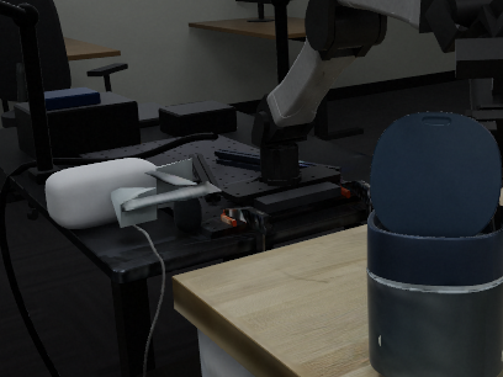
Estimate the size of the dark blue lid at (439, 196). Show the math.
Actual span ≈ 15.0 cm
Edge pixels: (439, 112), (439, 285)
Apparent span = 285 - 112 = 173 px
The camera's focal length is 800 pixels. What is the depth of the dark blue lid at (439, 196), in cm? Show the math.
Distance = focal length * actual span / apparent span = 800 * 15.0 / 173 = 69.4 cm
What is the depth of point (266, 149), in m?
1.266
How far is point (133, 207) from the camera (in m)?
1.104
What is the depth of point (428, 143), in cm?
69.8
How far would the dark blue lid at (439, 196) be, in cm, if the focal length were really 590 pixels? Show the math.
Distance = focal length * actual span / apparent span = 590 * 15.0 / 173 = 51.2 cm
